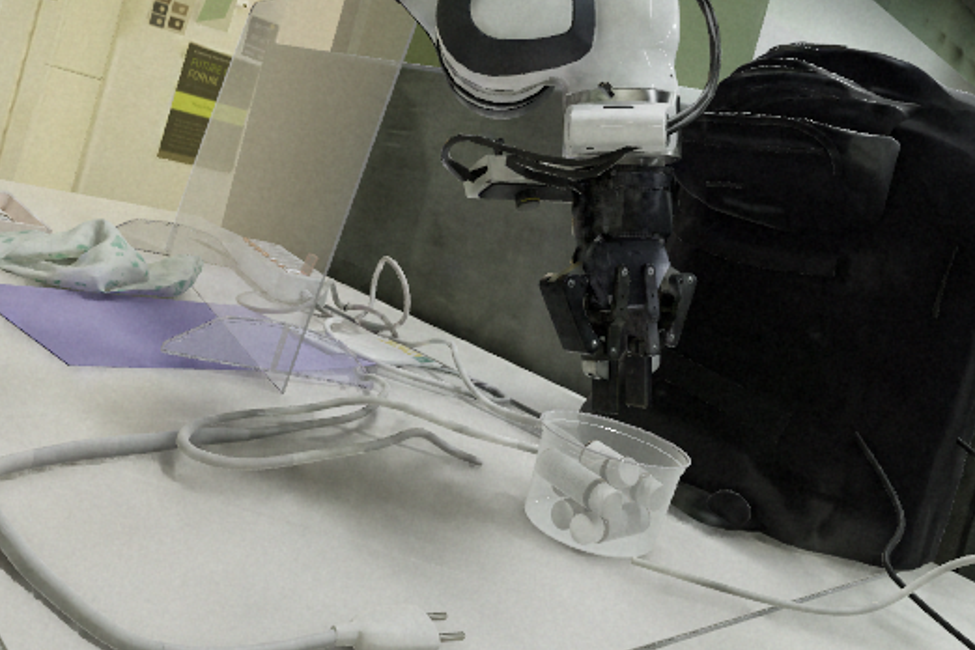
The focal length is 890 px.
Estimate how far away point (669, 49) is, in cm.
64.6
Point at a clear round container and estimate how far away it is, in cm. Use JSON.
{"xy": [634, 495], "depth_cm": 62.4}
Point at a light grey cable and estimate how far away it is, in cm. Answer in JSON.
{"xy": [406, 622], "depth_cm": 43.0}
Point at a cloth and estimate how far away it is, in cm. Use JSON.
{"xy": [23, 253], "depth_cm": 97.3}
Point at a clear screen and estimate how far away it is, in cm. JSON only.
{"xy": [303, 183], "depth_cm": 92.1}
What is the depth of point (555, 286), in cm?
61.3
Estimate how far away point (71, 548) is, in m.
0.446
